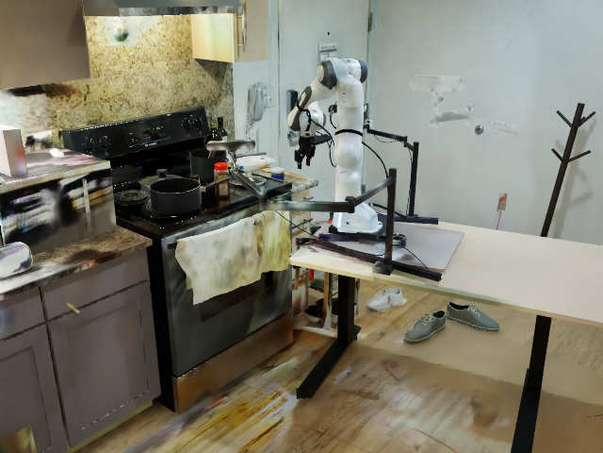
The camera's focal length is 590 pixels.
Prompt: closer one? the black saucepan at (165, 196) / the grey shoe at (421, 335)
Response: The black saucepan

Prompt: closer one? the spot at (578, 276) / the spot at (426, 406)
Response: The spot at (578, 276)

Prompt: closer one? the light towel at (224, 255) / the spot at (34, 341)
Response: The spot at (34, 341)

